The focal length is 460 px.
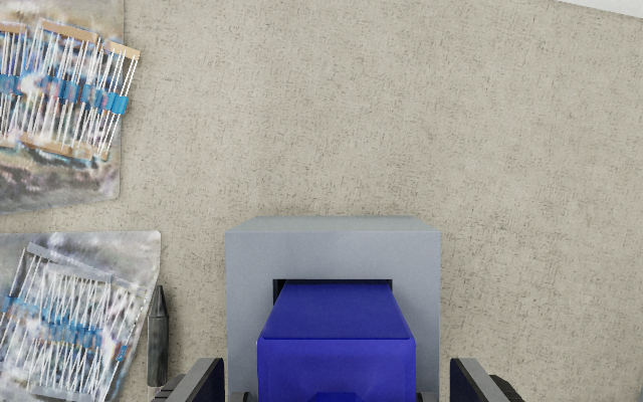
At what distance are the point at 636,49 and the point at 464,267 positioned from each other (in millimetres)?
153

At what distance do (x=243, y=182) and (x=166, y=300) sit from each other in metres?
0.083

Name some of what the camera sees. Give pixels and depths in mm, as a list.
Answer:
- pen (161, 349): 260 mm

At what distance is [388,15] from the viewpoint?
25.7 centimetres

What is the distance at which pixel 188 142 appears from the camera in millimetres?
263

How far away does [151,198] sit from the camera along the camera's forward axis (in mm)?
266

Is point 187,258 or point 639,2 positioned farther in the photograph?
point 639,2

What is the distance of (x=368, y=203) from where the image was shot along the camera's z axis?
262 mm

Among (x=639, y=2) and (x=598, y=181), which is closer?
(x=598, y=181)

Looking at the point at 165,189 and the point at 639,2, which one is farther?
the point at 639,2

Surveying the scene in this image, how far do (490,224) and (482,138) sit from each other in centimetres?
4.9

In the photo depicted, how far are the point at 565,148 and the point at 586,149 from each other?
1.2 cm

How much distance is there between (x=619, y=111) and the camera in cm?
25.6

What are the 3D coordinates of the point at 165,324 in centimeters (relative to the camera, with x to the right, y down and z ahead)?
(-8.9, 7.0, 26.1)

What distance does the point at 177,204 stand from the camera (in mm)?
266

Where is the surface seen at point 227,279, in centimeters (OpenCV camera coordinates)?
(-3.9, 3.3, 19.0)

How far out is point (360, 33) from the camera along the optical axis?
0.845 ft

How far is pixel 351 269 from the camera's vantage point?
18.8 cm
